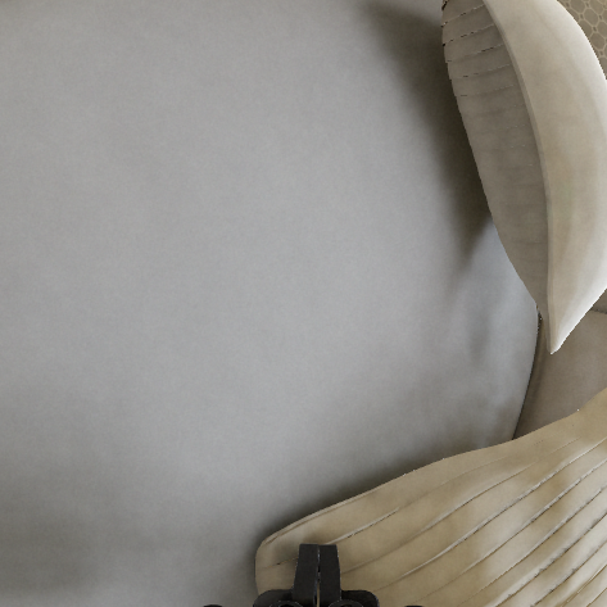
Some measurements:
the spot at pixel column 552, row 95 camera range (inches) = 6.2
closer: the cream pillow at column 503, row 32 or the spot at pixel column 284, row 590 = spot at pixel column 284, row 590
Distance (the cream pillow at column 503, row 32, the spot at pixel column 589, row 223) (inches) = 4.9
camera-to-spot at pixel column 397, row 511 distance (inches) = 5.8
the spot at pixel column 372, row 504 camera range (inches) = 6.0
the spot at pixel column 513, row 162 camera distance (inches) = 7.8
